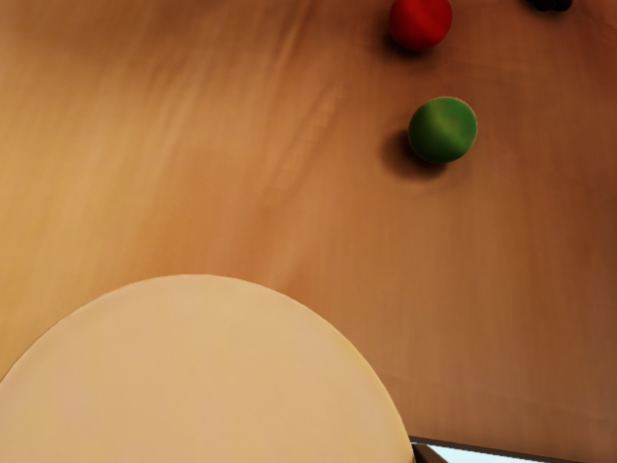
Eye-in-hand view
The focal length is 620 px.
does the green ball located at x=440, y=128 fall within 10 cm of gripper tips no
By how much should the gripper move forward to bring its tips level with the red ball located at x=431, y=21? 214 mm or so.
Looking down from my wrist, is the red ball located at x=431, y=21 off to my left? no
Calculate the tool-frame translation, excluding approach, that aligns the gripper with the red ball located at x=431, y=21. Go 99 mm right and 47 mm up.
